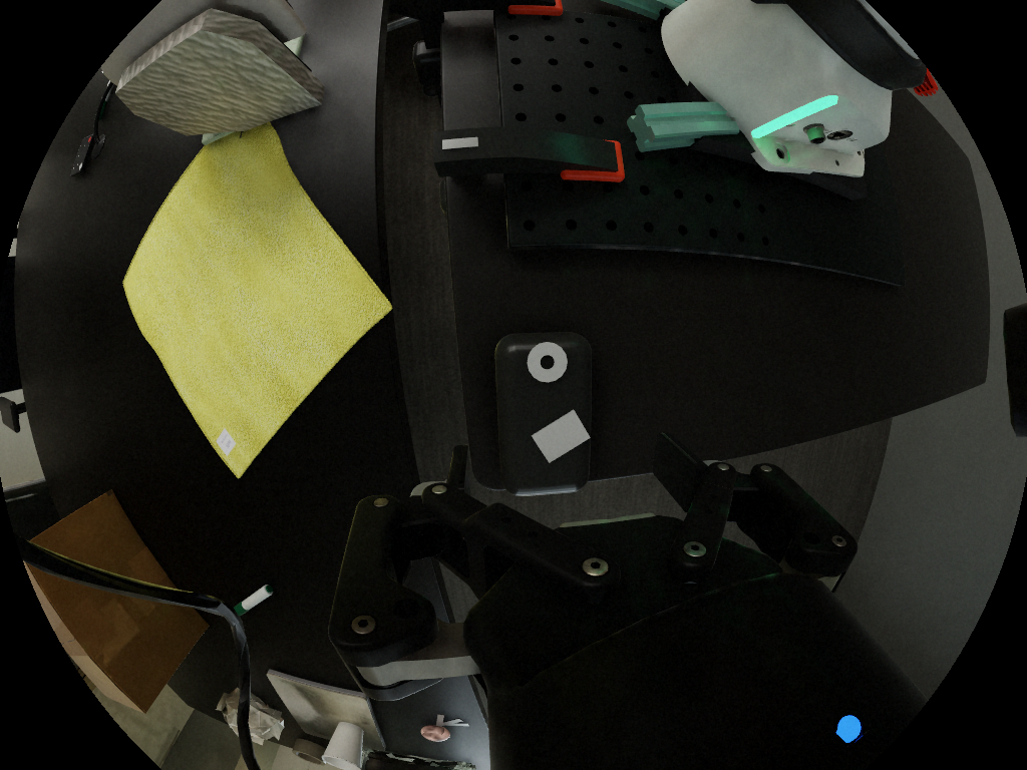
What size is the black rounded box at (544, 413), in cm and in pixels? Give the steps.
Physical size ≈ 9.6 cm
Edge pixels: (542, 333), (547, 494)
Size in the image = sqrt((547 - 542)^2 + (494 - 333)^2) = 161 px
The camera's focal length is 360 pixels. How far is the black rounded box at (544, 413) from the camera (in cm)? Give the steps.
Depth = focal length * physical size / size in the image = 360 * 9.6 / 161 = 21.5 cm
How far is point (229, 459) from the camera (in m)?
0.351
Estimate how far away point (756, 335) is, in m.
0.233
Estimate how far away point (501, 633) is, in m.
0.060
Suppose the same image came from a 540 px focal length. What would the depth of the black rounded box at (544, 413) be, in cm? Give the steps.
Depth = focal length * physical size / size in the image = 540 * 9.6 / 161 = 32.2 cm
